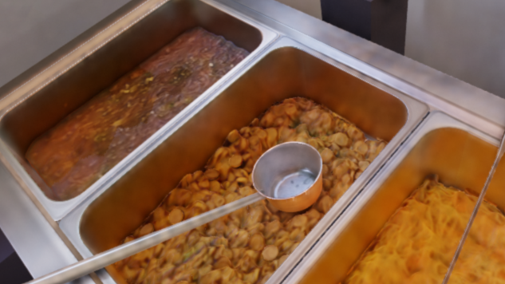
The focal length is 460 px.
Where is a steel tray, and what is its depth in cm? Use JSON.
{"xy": [116, 55], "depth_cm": 104.6}
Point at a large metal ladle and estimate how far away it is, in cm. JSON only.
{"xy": [295, 162], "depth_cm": 86.9}
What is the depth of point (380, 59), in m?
0.822
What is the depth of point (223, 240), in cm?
79.2
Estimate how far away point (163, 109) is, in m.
0.987
